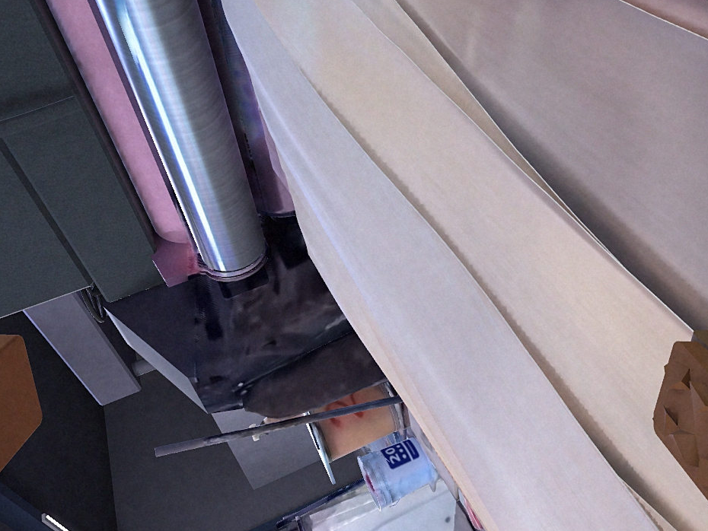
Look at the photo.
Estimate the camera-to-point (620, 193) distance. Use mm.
283 mm.
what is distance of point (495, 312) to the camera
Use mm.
Its depth is about 428 mm.
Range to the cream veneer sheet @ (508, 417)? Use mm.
It's roughly 478 mm from the lens.
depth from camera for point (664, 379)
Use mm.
About 63 mm.
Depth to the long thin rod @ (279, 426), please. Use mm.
1641 mm or so.
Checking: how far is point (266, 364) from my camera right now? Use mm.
Close to 1628 mm.
